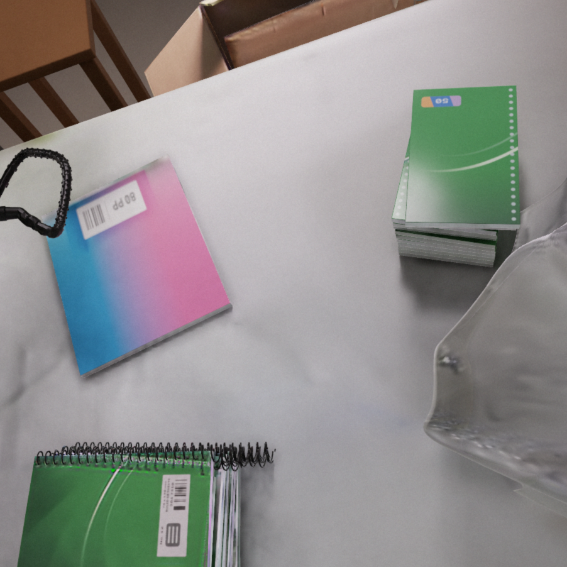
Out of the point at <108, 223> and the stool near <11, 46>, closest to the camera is the point at <108, 223>.
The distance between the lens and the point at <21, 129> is 140.3 cm.
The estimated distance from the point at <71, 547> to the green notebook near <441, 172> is 37.8 cm.
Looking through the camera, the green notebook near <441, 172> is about 46.7 cm away.
